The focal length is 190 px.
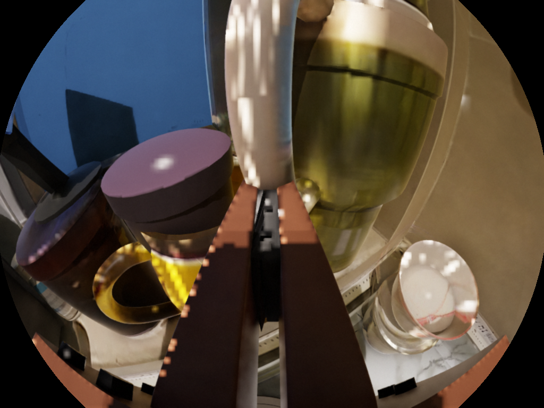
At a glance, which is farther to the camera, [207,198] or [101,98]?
[101,98]

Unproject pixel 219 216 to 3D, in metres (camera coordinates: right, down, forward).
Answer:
(-0.022, 0.005, 0.076)

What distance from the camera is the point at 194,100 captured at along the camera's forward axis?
0.442 ft

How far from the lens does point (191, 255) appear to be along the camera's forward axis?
65mm

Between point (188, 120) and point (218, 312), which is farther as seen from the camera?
point (188, 120)

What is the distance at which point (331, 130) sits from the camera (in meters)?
0.065

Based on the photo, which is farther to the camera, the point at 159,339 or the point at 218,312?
the point at 159,339

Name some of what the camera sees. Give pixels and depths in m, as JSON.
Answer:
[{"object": "yellow mug", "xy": [176, 257], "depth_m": 0.065}, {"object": "pink flower bowl", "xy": [432, 281], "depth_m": 0.144}]

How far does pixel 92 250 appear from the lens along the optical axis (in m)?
0.062

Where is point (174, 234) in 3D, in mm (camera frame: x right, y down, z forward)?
(-36, 11, 64)

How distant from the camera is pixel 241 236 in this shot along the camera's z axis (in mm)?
33

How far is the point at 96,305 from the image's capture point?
6.5cm

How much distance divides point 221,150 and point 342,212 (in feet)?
0.235

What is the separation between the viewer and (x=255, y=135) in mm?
38

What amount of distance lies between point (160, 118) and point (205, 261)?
153mm

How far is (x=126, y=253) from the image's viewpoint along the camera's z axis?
0.065 metres

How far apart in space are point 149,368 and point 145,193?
168 millimetres

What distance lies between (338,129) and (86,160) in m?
0.191
